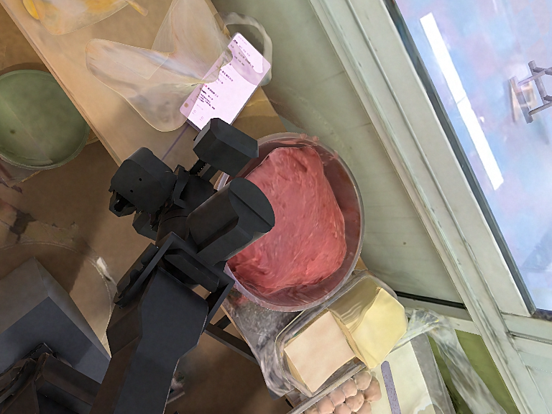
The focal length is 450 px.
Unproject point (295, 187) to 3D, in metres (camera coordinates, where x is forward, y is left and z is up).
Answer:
(0.610, -0.027, 0.026)

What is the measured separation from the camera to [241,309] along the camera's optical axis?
67.2 cm

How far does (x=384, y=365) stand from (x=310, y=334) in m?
0.201

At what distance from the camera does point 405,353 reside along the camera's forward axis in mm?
827

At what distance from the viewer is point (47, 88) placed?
870mm

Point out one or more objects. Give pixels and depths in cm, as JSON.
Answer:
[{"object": "wonton", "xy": [372, 391], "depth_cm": 76.3}, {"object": "wrapper", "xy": [312, 353], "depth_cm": 68.9}, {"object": "crumpled clear bag", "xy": [200, 45], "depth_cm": 51.6}, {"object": "shallow rectangular tray", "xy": [428, 375], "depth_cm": 83.6}, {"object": "spreader", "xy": [391, 396], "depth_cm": 80.6}]

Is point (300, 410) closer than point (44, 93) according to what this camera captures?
Yes

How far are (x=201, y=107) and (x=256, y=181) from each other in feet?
0.473

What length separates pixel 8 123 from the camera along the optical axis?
83.9cm

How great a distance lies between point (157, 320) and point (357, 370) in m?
0.480

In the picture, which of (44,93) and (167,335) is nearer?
(167,335)

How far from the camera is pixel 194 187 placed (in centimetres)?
48.1

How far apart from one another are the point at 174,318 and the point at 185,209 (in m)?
0.127

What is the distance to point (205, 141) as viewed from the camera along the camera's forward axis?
46.0cm

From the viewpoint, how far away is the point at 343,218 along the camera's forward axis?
70.7 cm

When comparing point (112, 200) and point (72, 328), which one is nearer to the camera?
point (112, 200)

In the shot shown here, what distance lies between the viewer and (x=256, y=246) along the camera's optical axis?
22.63 inches

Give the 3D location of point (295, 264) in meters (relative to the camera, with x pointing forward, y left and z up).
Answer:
(0.638, -0.027, -0.082)
